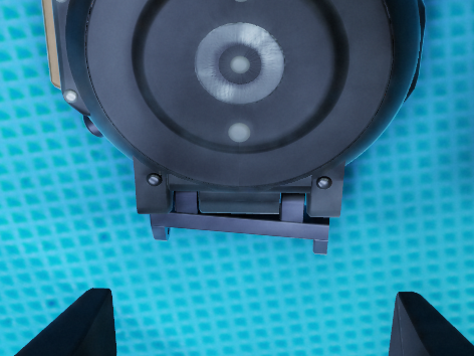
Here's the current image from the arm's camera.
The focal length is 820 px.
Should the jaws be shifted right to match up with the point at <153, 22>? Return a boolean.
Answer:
false
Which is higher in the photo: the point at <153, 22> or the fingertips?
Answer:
the point at <153, 22>
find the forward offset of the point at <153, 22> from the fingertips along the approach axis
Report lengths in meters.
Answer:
0.007
